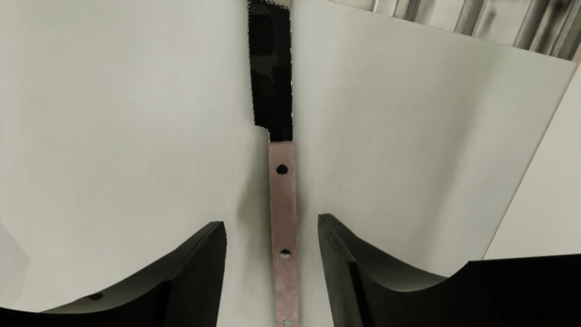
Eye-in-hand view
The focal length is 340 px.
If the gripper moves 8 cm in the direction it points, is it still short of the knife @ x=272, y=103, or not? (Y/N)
N.
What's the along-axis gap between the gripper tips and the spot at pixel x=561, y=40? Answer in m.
0.071 m.
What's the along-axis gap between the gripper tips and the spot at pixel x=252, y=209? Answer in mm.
19 mm ahead.
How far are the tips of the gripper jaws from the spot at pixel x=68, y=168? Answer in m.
About 0.101 m.
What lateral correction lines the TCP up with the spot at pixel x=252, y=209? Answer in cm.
Roughly 1.0 cm to the left.
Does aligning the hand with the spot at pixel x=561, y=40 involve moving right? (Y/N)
Y.
